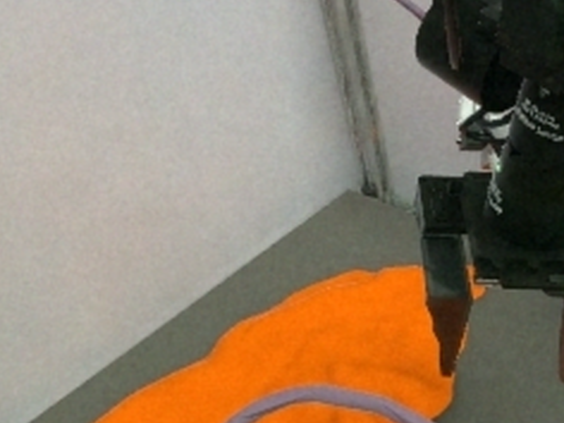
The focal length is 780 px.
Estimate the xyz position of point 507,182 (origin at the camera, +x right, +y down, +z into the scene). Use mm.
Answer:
(123, -14, 452)

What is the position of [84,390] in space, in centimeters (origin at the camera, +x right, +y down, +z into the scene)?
(-21.7, 19.7, 82.9)

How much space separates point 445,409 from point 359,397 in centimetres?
47.1

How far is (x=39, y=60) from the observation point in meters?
0.71

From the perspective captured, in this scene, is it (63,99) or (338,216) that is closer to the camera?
(63,99)

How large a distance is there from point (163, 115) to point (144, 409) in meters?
0.30

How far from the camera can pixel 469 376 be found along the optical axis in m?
0.73

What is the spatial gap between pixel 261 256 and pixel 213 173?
0.13m

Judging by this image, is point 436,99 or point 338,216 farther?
point 338,216

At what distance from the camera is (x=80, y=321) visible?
81.4cm

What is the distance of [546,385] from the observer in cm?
69.8

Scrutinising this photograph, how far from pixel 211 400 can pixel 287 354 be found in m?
0.09

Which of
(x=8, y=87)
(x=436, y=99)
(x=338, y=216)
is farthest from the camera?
(x=338, y=216)

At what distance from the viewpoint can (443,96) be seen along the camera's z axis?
2.946 ft

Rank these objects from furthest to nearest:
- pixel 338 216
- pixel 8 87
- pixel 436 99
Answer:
pixel 338 216 → pixel 436 99 → pixel 8 87

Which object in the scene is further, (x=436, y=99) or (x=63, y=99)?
(x=436, y=99)

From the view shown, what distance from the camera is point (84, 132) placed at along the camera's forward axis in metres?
0.76

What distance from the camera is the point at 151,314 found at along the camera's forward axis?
87.4 centimetres

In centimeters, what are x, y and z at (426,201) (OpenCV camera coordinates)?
(9.0, -0.5, 51.2)

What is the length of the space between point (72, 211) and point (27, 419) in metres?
0.23

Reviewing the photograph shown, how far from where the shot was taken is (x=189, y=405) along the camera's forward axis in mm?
746

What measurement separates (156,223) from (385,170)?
328mm

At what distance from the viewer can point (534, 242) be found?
0.46 metres
